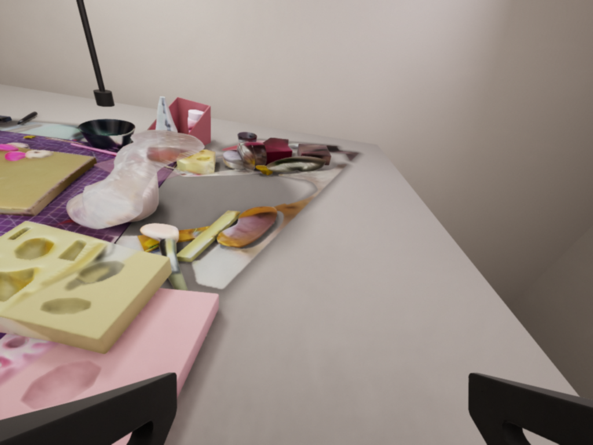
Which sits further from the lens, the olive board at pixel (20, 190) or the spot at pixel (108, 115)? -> The spot at pixel (108, 115) lies farther out.
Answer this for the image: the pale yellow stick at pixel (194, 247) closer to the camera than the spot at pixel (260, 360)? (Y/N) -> N
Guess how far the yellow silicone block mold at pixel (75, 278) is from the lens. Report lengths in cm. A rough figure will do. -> About 19 cm.
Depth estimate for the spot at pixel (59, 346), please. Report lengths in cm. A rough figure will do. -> Depth: 17 cm.
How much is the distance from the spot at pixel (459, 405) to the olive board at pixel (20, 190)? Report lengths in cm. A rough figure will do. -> Around 49 cm, point to point.
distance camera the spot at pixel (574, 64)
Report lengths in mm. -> It's about 652 mm away.
